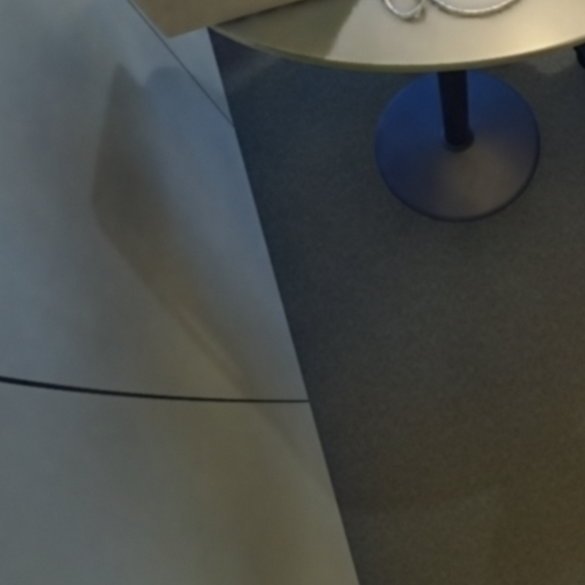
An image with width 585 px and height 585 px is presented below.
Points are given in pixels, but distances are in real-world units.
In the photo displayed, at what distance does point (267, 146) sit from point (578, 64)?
111.7cm

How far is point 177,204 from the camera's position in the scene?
1079 millimetres

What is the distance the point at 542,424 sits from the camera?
1353 millimetres

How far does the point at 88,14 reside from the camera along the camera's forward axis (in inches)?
35.45

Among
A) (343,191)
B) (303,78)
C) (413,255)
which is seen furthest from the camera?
(303,78)

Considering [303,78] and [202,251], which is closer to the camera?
[202,251]

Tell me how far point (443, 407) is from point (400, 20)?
1.165 meters

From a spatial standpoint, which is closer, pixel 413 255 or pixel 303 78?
pixel 413 255

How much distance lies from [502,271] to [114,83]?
45.24 inches

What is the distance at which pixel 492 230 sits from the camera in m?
1.496

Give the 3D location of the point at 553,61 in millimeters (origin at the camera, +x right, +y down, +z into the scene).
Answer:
(898, -715, 1516)

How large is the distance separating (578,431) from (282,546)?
857 mm

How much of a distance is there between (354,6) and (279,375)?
39.46 inches

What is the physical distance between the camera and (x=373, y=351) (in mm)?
1537

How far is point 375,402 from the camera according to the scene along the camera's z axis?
1.506 metres

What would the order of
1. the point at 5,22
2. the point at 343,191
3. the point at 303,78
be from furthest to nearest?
the point at 303,78 → the point at 343,191 → the point at 5,22

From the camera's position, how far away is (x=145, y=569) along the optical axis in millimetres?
589

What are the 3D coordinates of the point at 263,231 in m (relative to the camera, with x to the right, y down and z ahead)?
(-0.093, -0.198, 1.715)

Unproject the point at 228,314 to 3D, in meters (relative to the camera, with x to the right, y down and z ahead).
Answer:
(-0.139, 0.050, 1.163)

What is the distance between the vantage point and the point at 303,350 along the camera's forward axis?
1598 mm

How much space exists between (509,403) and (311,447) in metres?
0.550

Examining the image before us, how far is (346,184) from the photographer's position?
1662 millimetres
